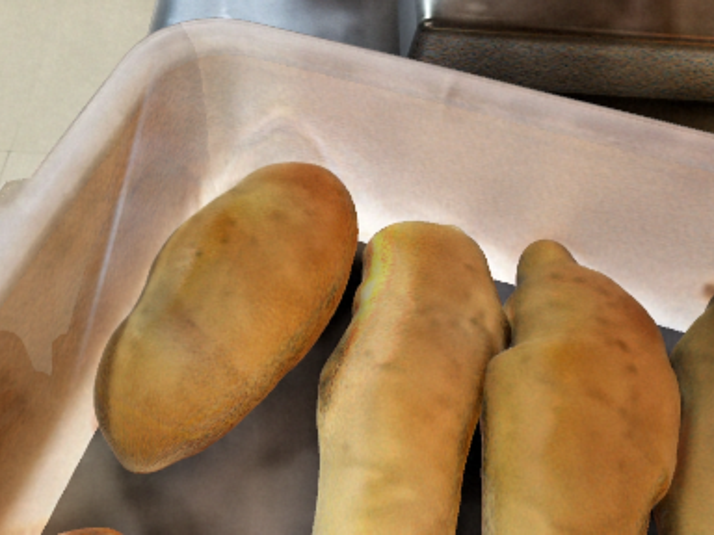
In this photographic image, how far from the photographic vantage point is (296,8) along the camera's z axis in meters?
0.454

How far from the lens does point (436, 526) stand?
25.1 cm

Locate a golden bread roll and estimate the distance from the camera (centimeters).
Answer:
(385, 480), 25.2 centimeters

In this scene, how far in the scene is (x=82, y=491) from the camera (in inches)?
10.65

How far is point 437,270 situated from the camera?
0.985ft

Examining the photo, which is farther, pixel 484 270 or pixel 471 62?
pixel 471 62

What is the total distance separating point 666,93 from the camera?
42.8 cm

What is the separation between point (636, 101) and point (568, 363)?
0.212 m

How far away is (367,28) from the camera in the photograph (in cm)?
44.8

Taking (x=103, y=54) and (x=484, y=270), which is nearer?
(x=484, y=270)

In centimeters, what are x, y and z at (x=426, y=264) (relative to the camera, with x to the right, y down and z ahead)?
(2.6, -0.1, 30.2)

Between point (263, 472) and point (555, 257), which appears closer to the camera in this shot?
point (263, 472)

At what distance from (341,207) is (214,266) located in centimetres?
6.2

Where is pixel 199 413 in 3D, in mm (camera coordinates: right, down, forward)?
(-51, 48, 262)

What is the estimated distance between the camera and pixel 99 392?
0.267 meters

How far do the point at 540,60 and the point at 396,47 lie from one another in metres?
0.078

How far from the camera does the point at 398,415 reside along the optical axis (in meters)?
0.264

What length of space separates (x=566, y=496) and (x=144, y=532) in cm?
13.6
